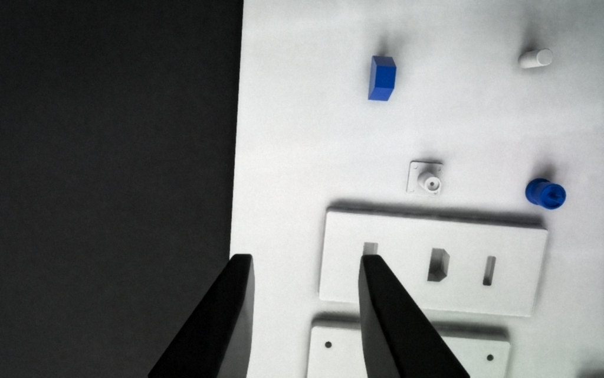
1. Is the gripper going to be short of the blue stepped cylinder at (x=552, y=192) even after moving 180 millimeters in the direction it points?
no
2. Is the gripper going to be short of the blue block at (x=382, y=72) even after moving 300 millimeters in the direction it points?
no
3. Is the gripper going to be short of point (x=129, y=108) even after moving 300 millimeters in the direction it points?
no
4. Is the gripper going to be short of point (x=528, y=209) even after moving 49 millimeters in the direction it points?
yes
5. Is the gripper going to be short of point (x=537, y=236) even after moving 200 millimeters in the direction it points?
no
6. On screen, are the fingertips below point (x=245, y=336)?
no
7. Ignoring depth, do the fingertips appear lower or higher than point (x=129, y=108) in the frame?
lower
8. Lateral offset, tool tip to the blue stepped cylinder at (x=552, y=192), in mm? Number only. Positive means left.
-124
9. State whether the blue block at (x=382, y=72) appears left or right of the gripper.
right
